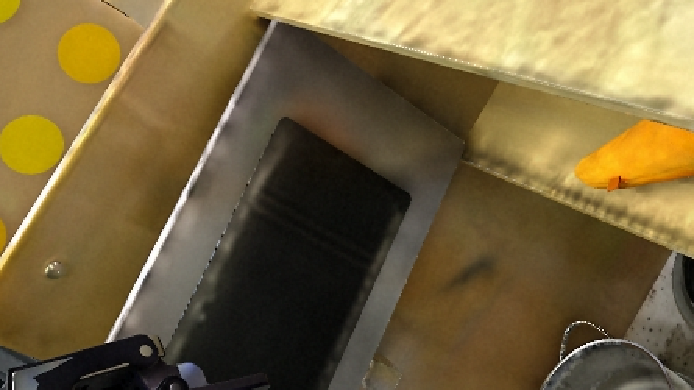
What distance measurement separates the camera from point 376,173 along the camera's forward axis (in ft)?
1.810

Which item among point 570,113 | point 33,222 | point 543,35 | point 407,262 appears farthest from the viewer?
point 407,262

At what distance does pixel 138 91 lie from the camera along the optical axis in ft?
1.643

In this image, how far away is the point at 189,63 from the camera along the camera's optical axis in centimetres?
50.9

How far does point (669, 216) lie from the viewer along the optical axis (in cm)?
43.9

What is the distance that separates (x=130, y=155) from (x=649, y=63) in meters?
0.333

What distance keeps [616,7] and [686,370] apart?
1.570 feet

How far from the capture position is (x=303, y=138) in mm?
522

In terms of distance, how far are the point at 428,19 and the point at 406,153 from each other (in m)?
0.214

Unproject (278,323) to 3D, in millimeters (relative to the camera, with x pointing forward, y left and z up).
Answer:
(524, 39, -75)

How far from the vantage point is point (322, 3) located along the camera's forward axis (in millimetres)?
441

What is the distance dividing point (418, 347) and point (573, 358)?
123mm

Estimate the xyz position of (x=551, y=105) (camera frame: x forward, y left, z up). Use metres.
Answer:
(0.550, -0.129, 0.057)

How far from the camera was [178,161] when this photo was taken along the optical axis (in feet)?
1.710

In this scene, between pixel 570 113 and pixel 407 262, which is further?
pixel 407 262

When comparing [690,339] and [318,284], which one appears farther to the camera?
[690,339]

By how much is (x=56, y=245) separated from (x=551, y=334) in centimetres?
37.6

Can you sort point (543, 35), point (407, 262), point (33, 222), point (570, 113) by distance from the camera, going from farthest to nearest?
1. point (407, 262)
2. point (570, 113)
3. point (33, 222)
4. point (543, 35)

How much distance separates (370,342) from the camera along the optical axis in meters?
0.561

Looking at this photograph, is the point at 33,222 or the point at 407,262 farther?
the point at 407,262

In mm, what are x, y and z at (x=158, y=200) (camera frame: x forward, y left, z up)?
(522, 107, -3)

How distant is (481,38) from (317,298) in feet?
0.842

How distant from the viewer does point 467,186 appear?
0.616 meters
